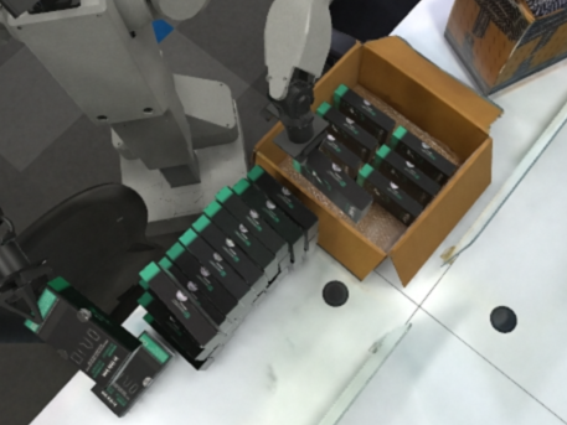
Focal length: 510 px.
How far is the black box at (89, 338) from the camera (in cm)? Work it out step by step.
True span ~ 20.4 cm
Edge pixels: (37, 297), (125, 367)
Apparent span = sqrt((125 - 37)**2 + (367 - 297)**2) = 112 px
Distance = focal length * true span / apparent span = 510 * 20.4 / 112 = 92.9 cm
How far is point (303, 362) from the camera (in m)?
1.394
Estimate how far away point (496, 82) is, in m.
1.552
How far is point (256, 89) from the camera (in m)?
2.455
